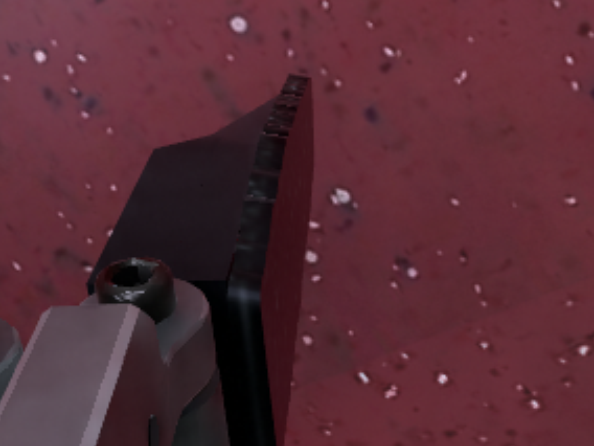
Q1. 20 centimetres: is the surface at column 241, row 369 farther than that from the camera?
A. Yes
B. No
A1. B. No

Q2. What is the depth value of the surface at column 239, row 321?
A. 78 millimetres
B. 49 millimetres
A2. A. 78 millimetres

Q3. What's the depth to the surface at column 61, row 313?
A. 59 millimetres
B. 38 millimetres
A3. A. 59 millimetres

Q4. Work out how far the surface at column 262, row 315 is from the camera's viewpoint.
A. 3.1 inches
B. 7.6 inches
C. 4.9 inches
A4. A. 3.1 inches

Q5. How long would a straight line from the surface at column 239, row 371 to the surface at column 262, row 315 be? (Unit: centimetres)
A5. 0.6 centimetres

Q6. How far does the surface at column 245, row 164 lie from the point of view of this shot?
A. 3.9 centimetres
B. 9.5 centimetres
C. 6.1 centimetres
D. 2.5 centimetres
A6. B. 9.5 centimetres

